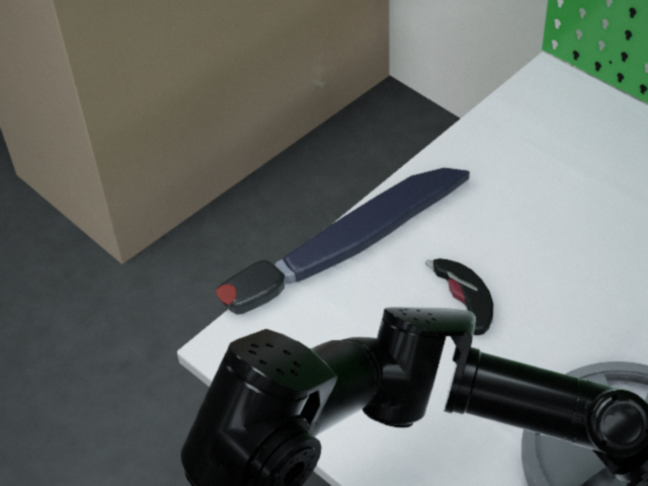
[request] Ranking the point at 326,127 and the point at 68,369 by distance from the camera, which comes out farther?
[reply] The point at 326,127
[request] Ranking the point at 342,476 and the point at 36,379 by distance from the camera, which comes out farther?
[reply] The point at 36,379
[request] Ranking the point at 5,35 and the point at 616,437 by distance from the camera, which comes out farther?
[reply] The point at 5,35
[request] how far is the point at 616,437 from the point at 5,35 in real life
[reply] 5.7 feet
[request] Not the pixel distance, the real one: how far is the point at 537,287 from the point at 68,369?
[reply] 4.1 feet
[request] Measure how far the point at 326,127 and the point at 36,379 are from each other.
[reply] 3.4 feet
